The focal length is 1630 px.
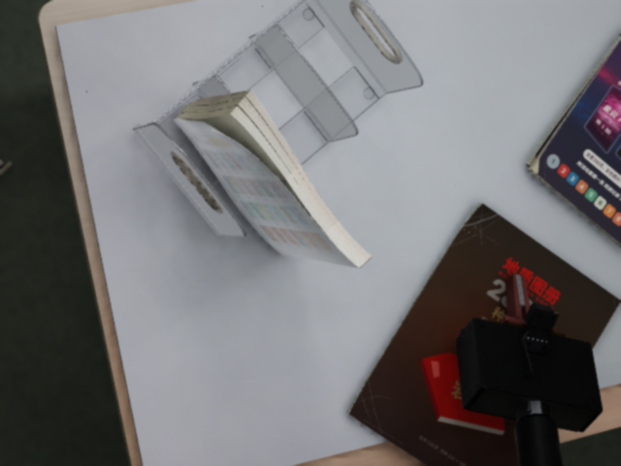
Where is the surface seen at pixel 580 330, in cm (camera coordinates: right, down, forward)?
(30.0, 10.8, 180.4)

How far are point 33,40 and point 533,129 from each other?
836 mm

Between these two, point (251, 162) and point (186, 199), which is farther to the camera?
point (186, 199)

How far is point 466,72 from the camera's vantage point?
1.76 metres

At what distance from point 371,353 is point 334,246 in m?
0.32

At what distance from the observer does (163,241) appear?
5.496ft

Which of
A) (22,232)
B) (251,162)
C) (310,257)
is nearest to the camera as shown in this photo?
(251,162)

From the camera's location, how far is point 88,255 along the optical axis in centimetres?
167.3

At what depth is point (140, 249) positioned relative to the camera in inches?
65.69

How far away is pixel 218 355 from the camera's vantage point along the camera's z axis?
5.565ft

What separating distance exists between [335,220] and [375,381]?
33.8 cm

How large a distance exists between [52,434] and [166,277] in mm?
734

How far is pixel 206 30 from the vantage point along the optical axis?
5.509 ft

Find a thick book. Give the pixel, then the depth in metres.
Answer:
[229,143], 1.471 metres

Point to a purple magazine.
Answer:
[538, 149]

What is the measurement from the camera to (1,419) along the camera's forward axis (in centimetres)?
231.2

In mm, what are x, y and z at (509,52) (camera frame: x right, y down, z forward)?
(218, -196, 1775)

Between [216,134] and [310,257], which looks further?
[310,257]

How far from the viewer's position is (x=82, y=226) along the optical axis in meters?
1.67
